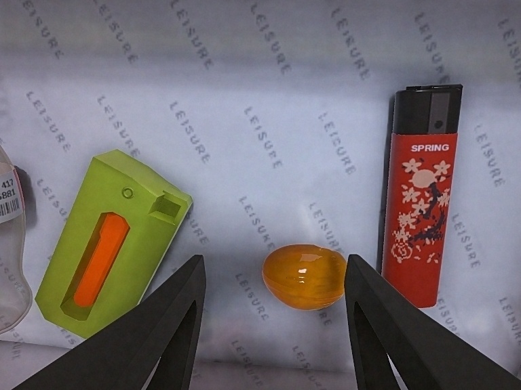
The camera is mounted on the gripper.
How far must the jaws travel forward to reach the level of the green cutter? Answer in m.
0.009 metres.
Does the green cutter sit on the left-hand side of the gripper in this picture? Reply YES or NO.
YES.
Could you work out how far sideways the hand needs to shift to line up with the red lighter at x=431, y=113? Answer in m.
0.049 metres right.
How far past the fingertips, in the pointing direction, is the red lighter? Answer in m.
0.025 metres.
